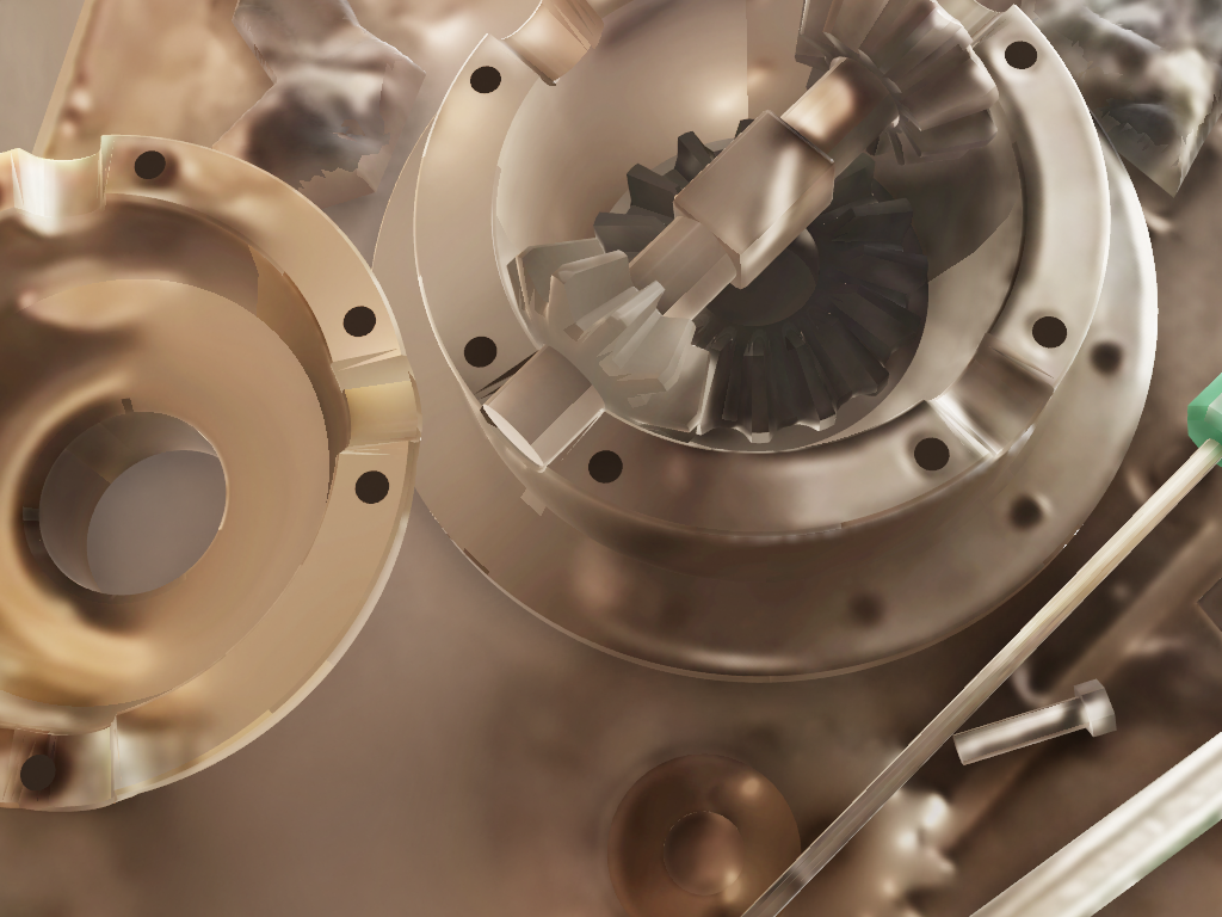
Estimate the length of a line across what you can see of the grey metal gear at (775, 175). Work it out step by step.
True size ~ 14.4 cm
Edge pixels: (510, 440), (943, 8)
Size in pixels = sqrt((943 - 510)**2 + (440 - 8)**2) = 612 px
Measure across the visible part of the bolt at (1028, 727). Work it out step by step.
True size ~ 4.0 cm
Edge pixels: (957, 750), (1110, 703)
Size in pixels = sqrt((1110 - 957)**2 + (750 - 703)**2) = 160 px
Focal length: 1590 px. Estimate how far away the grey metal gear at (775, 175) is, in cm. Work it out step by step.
Distance from the camera = focal length * true size / size in pixels = 1590 * 14.4 / 612 = 37.4 cm
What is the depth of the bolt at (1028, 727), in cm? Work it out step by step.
Distance from the camera = focal length * true size / size in pixels = 1590 * 4.0 / 160 = 39.8 cm
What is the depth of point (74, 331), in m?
0.423
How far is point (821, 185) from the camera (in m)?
0.377
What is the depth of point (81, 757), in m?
0.360
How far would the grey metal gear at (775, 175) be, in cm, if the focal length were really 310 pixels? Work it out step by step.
Distance from the camera = focal length * true size / size in pixels = 310 * 14.4 / 612 = 7.3 cm
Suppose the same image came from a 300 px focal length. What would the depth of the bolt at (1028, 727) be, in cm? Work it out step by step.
Distance from the camera = focal length * true size / size in pixels = 300 * 4.0 / 160 = 7.5 cm
